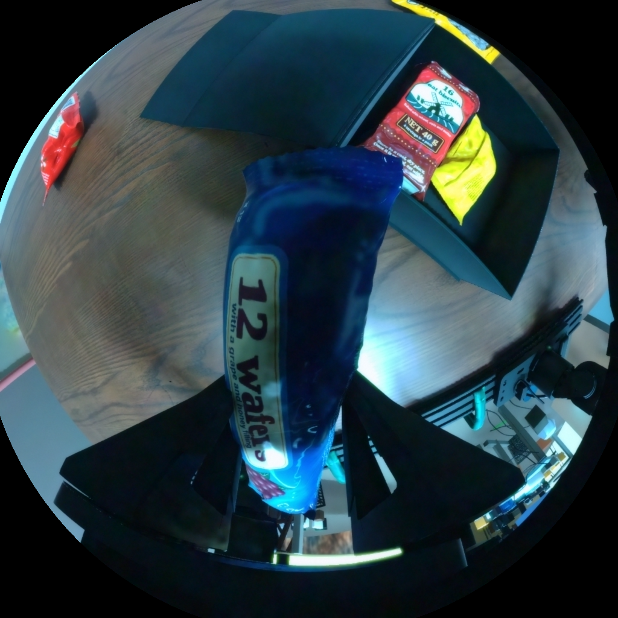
<question>to get to the yellow snack wrapper @ (461, 177), which way does the gripper go and how far on each axis
[millimetres]</question>
<answer>144 right, 111 up, 106 forward</answer>
